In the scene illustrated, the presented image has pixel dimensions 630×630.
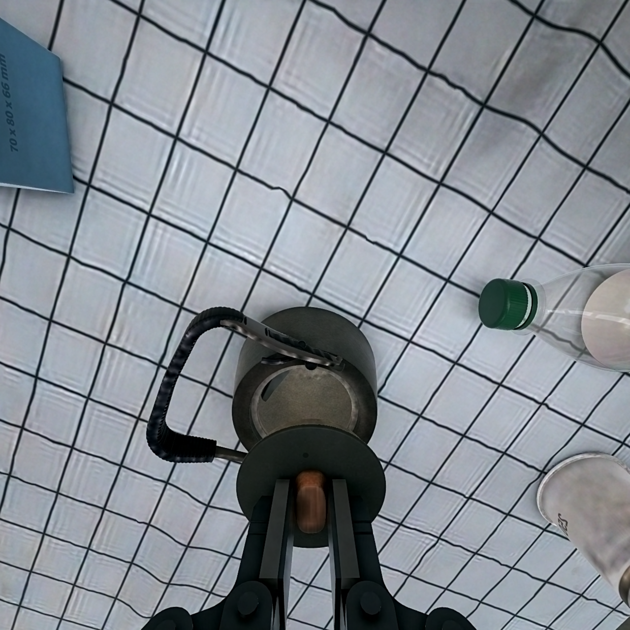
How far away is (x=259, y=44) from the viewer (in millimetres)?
172

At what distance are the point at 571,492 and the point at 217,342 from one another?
0.915 feet

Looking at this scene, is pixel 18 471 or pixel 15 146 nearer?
pixel 15 146

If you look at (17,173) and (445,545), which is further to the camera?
(445,545)

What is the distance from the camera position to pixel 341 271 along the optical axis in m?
0.201

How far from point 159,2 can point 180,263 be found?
0.451 ft

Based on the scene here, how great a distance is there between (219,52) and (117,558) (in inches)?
15.33

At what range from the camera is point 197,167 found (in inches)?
7.42

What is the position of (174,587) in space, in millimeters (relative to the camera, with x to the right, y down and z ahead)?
(-124, 241, 276)

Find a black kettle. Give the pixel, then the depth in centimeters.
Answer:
[329, 344], 16.7 centimeters

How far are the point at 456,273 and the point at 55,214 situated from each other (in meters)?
0.256

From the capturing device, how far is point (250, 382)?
164 mm

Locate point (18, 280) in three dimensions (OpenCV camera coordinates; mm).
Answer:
(-195, -23, 206)

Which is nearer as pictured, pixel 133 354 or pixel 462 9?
pixel 462 9

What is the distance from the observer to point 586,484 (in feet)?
0.741

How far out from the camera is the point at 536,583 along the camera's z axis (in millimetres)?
282

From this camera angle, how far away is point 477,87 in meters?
0.178

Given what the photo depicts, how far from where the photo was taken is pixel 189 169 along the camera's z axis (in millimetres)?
189
